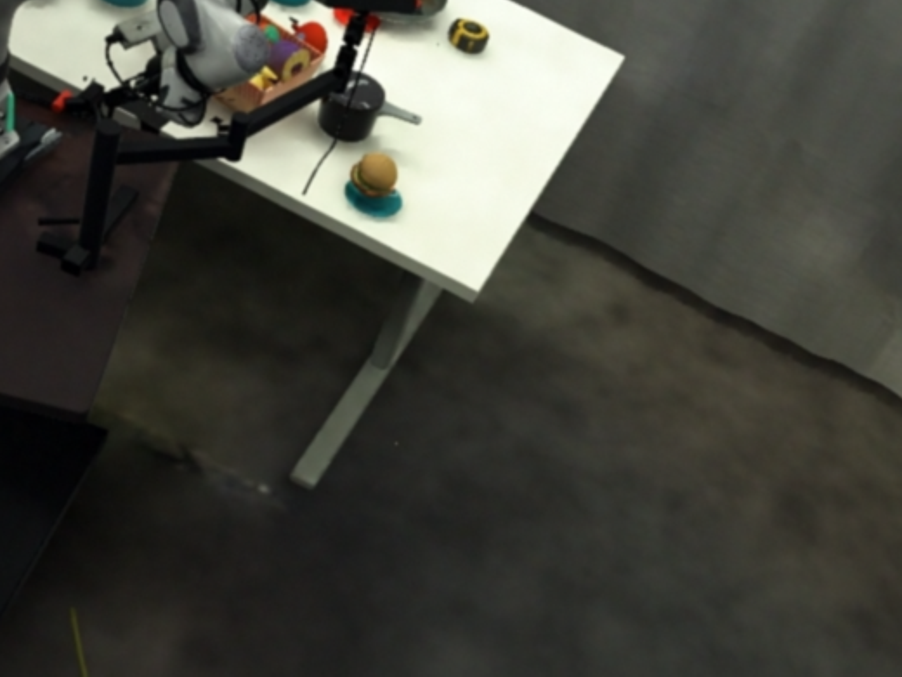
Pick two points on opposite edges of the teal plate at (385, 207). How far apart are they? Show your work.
Real size ≈ 10.0 cm
Edges: (345, 196), (402, 205)
Size in pixels = √((402 − 345)² + (205 − 196)²) = 58 px
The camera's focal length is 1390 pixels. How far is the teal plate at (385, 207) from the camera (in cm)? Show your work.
Distance from the camera = focal length × real size / size in pixels = 1390 × 10.0 / 58 = 239.7 cm
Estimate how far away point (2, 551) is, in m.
2.431
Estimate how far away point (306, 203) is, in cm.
234.2
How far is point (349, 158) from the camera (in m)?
2.463
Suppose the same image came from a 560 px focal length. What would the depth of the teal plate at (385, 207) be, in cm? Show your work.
Distance from the camera = focal length × real size / size in pixels = 560 × 10.0 / 58 = 96.6 cm
